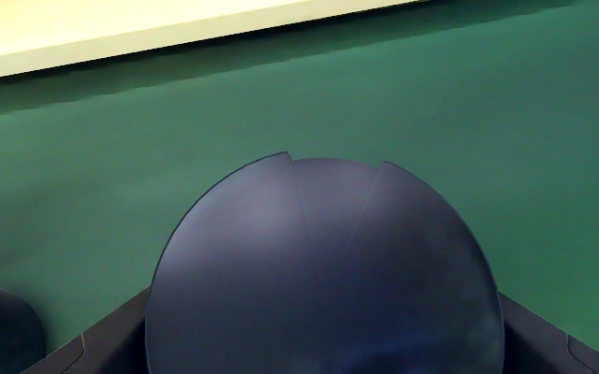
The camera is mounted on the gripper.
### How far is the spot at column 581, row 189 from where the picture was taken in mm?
220mm.

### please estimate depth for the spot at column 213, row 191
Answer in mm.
92mm.

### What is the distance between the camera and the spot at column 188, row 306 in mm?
82mm.

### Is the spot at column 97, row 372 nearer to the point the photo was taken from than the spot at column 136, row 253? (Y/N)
Y.

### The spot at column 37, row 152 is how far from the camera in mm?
227mm.

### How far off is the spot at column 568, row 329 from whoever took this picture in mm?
191mm.

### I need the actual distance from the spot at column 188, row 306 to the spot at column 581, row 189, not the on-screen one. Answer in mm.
230mm.

